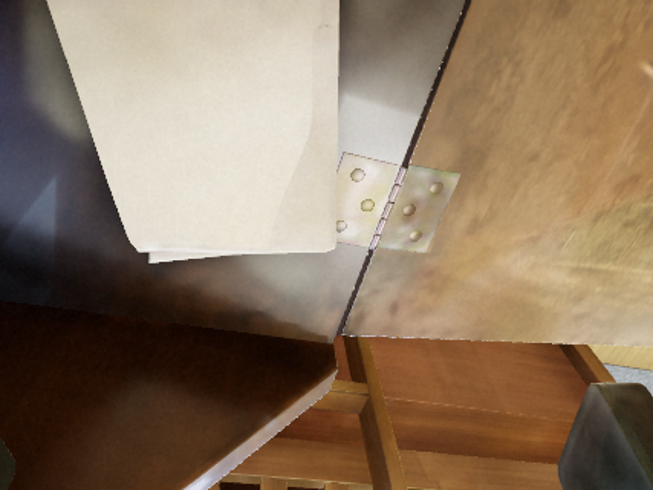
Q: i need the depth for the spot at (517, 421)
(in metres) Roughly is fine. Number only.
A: 1.10
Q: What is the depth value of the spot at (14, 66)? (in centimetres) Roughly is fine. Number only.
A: 18
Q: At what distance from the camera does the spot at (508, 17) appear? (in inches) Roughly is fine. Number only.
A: 8
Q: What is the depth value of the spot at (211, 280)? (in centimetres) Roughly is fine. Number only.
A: 24
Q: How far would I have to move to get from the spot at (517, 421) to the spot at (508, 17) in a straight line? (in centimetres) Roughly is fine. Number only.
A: 109
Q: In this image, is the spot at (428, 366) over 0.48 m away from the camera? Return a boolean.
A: True
